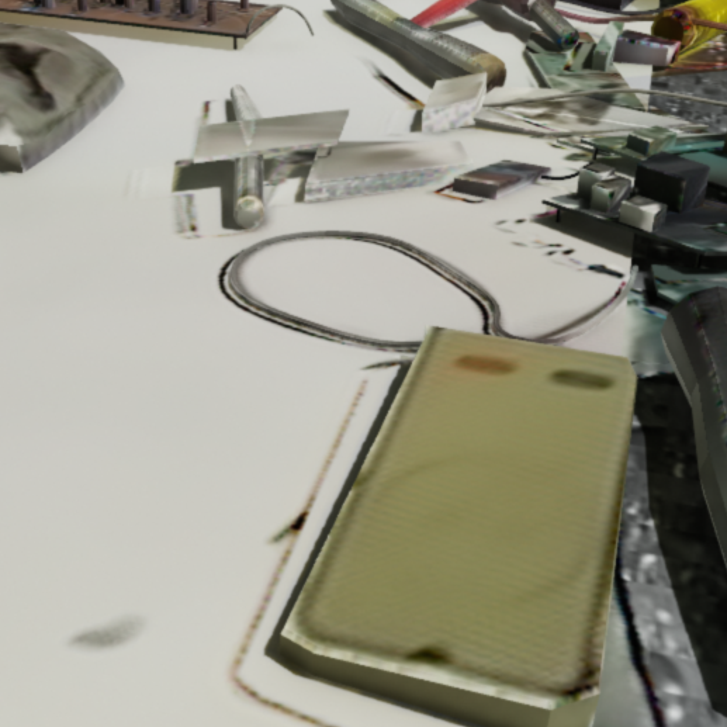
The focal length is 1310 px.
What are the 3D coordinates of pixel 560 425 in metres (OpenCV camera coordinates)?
(0.055, 0.018, 0.370)

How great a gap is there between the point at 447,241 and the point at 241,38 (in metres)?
0.25

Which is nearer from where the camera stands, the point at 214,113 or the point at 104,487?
the point at 104,487

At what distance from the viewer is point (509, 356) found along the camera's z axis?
1.320 feet

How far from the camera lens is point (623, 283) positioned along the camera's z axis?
18.85 inches

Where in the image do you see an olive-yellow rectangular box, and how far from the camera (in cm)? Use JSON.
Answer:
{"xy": [523, 516], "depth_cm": 33.6}

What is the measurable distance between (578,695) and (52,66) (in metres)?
0.41

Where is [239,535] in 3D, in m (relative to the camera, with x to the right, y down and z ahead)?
(-0.033, 0.045, 0.343)

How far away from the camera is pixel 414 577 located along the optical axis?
12.46 inches

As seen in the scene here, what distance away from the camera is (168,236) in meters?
0.49

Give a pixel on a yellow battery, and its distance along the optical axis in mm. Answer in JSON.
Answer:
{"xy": [719, 9], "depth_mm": 714}

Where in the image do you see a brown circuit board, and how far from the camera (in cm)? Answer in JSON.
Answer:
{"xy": [182, 14], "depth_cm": 70.2}

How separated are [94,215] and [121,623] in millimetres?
232

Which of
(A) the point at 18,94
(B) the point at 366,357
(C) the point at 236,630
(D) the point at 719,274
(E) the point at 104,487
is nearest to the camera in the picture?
(C) the point at 236,630

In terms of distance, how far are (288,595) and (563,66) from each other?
0.41m

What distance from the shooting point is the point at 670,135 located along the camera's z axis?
0.57 meters

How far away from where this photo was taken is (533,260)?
0.49 metres

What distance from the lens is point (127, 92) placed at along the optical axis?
62.1 centimetres

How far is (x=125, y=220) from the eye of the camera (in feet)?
1.65

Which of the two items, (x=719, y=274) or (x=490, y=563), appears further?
(x=719, y=274)
